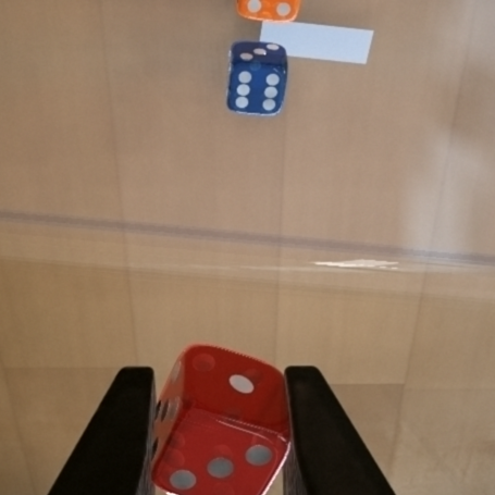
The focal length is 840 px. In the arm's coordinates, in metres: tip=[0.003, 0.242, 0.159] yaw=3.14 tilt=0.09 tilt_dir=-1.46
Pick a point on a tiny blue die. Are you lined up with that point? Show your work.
Tiny blue die: pixel (246, 64)
Spot straight below the gripper: (219, 13)
Gap right in the picture ~ 0.006 m
Gap up in the picture ~ -0.006 m
Picture right, in the arm's axes = (cos(yaw), sin(yaw)) = (cos(3.14), sin(3.14)) = (-1.000, 0.002)
Picture up, in the arm's axes = (-sin(yaw), cos(yaw)) = (-0.002, -1.000)
Move = gap right * picture right + gap up * picture up = 0.006 * (-1.000, 0.002) + (-0.006) * (-0.002, -1.000) = (-0.006, 0.006) m
Goal = tip + move = (0.003, 0.242) + (-0.006, 0.006) = (-0.003, 0.248) m
Distance to move = sqrt((-0.006)**2 + 0.006**2) = 0.008 m
Lined up (within 0.02 m)? 0.008 < 0.02, so yes
